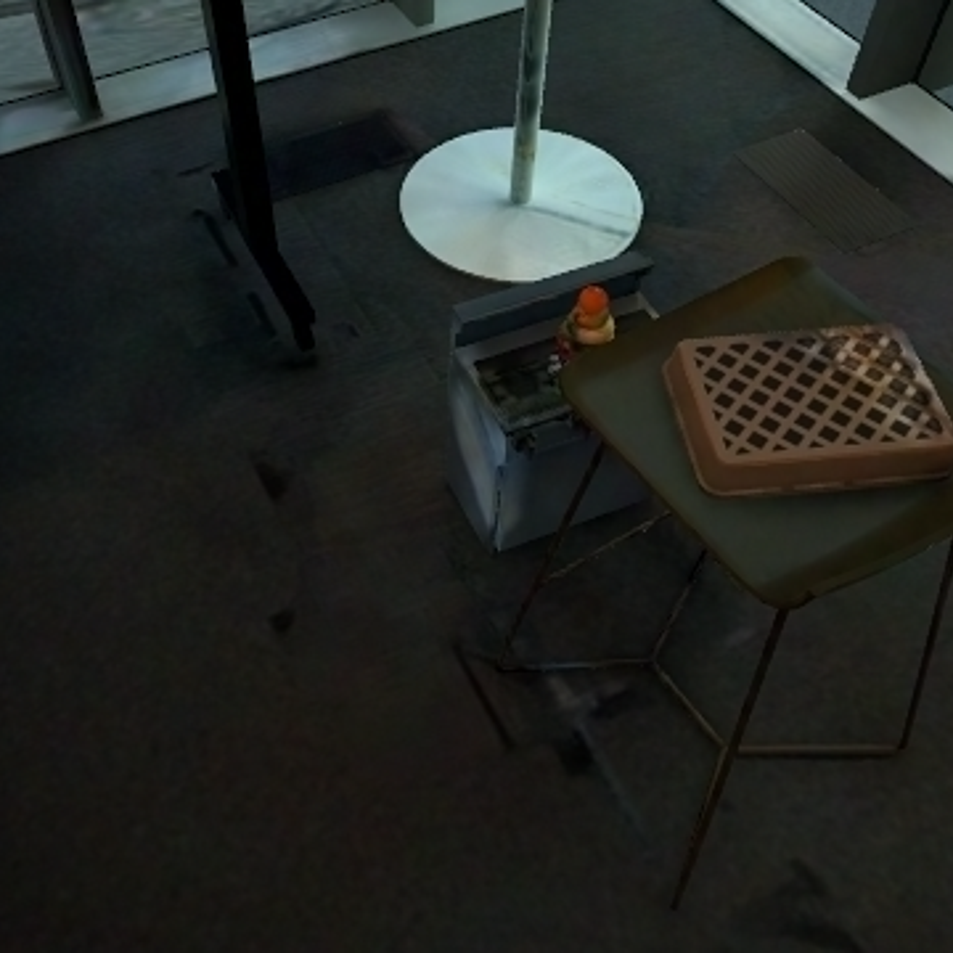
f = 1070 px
[INFO] Euclidean the olive-green stool seen at x=800, y=567–the brown basket seen at x=861, y=432 (millimeters): 176
[INFO] the brown basket measured length (millimeters): 292
